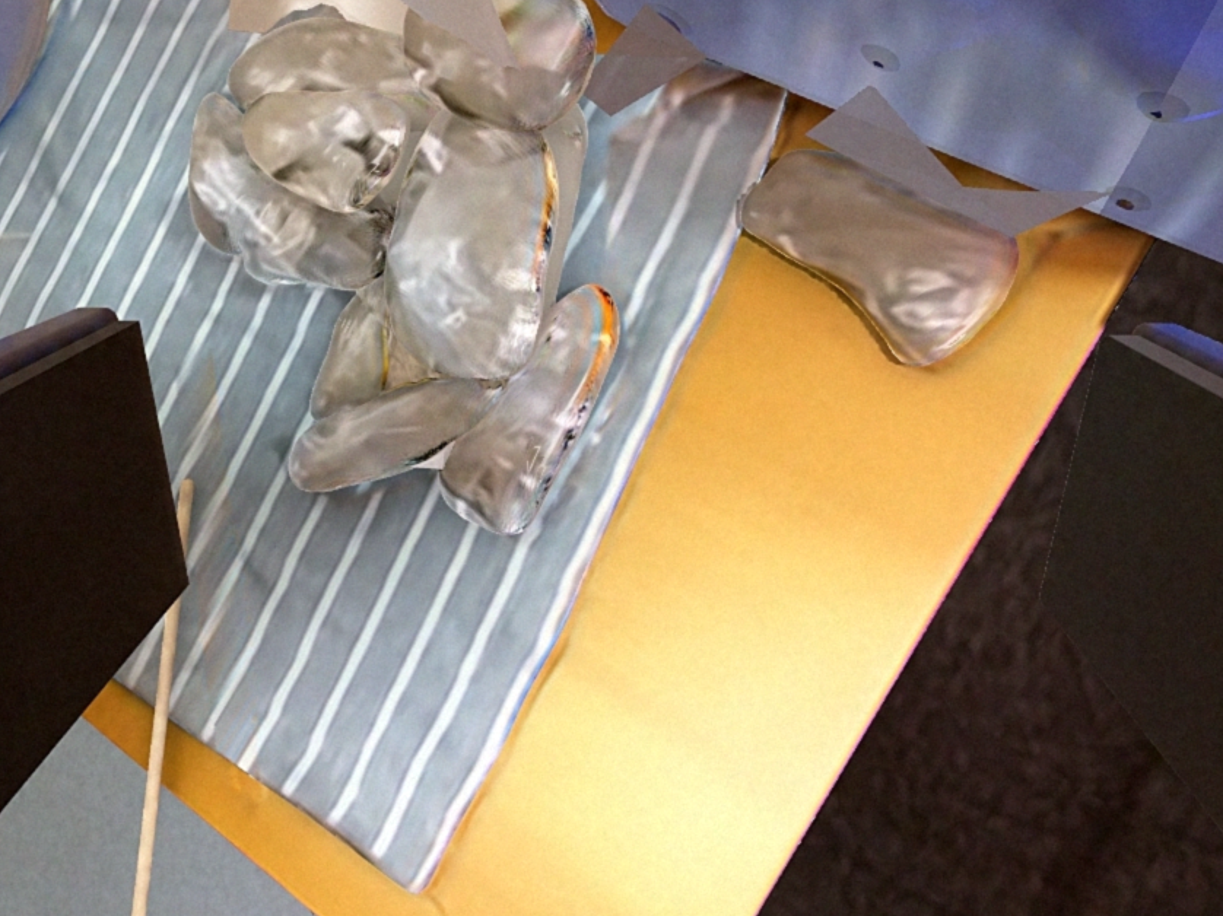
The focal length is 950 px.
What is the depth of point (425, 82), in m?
0.32
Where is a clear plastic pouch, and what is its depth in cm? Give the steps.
Position in the image: (908, 204)
Edge pixels: (822, 121), (1012, 282)
Span in pixels = sqrt((1012 - 822)**2 + (282 - 121)**2) = 249 px
Actual span ~ 7.8 cm
Distance = focal length * actual span / span in pixels = 950 * 7.8 / 249 = 29.8 cm
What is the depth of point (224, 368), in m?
0.37
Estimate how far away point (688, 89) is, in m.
0.33
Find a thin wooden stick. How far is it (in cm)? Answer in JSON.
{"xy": [171, 636], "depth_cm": 35.3}
